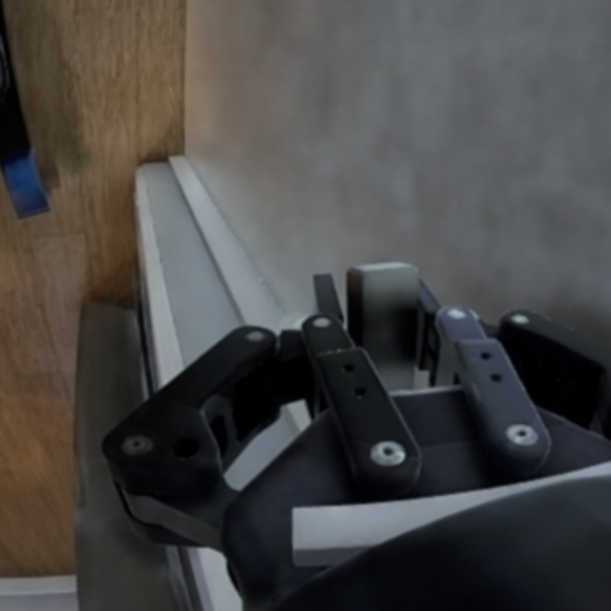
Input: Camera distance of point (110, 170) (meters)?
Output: 0.913 m
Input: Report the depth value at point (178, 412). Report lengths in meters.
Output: 0.091 m
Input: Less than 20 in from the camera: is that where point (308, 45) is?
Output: yes
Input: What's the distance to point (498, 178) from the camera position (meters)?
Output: 0.156 m
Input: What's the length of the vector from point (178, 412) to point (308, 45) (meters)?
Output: 0.287 m
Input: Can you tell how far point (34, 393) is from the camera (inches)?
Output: 44.0 in
